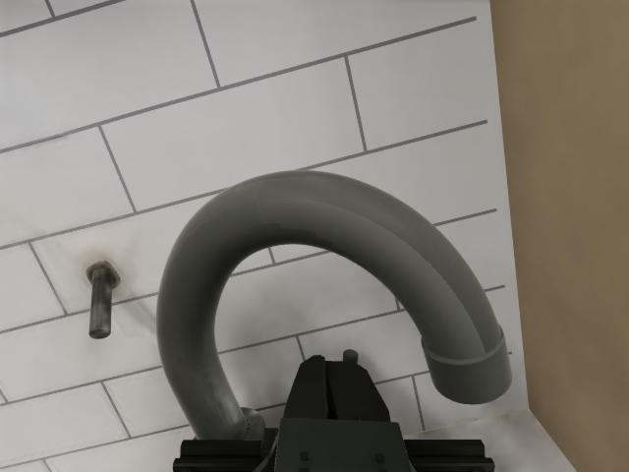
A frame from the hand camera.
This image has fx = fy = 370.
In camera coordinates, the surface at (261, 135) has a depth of 0.15 meters.
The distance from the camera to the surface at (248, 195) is 0.10 meters.
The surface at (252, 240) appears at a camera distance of 0.10 meters.
